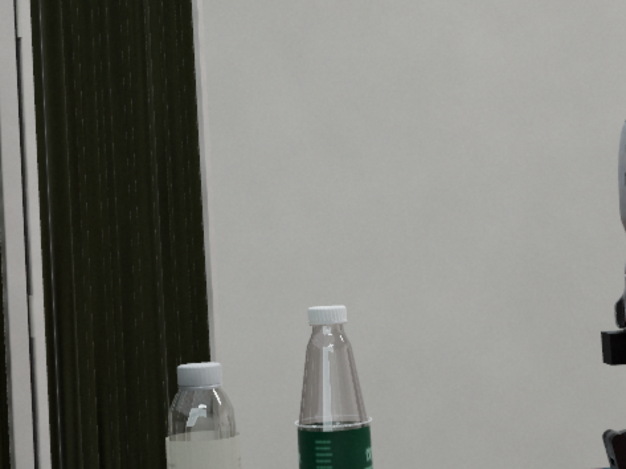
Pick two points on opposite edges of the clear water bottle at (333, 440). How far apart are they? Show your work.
Real size ≈ 6.1 cm
Opposite edges: (298, 442), (370, 438)
Size in the image = √((370 - 298)² + (442 - 438)²) = 72 px
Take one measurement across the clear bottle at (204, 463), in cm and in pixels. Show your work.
Real size ≈ 6.5 cm
Opposite edges: (166, 465), (240, 462)
Size in the image = √((240 - 166)² + (465 - 462)²) = 74 px
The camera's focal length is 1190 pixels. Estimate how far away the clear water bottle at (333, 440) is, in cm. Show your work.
Distance from the camera = focal length × real size / size in the image = 1190 × 6.1 / 72 = 100.8 cm
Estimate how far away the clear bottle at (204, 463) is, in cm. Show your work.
Distance from the camera = focal length × real size / size in the image = 1190 × 6.5 / 74 = 104.5 cm
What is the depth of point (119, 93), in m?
1.520
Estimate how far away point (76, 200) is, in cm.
139.0
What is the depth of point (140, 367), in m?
1.528
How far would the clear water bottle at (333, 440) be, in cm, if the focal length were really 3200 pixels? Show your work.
Distance from the camera = focal length × real size / size in the image = 3200 × 6.1 / 72 = 271.1 cm
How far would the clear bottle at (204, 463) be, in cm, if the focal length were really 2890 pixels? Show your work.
Distance from the camera = focal length × real size / size in the image = 2890 × 6.5 / 74 = 253.9 cm
